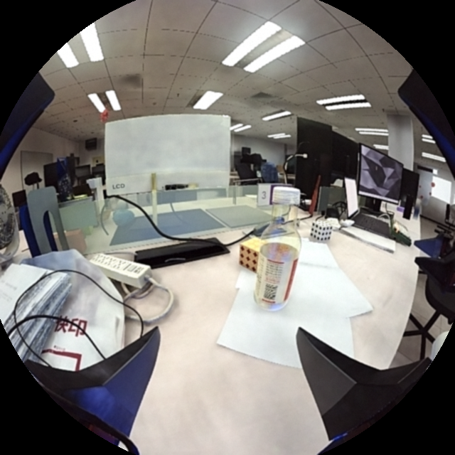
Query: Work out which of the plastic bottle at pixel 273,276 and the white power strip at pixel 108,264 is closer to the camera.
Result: the plastic bottle
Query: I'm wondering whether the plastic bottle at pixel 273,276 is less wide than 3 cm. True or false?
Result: false
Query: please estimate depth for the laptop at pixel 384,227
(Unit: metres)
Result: approximately 0.640 m
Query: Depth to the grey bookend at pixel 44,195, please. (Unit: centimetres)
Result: approximately 24.3 cm
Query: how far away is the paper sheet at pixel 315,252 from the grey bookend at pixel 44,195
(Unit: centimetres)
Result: approximately 77.9 cm
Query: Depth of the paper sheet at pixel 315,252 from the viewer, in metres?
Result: approximately 0.455 m
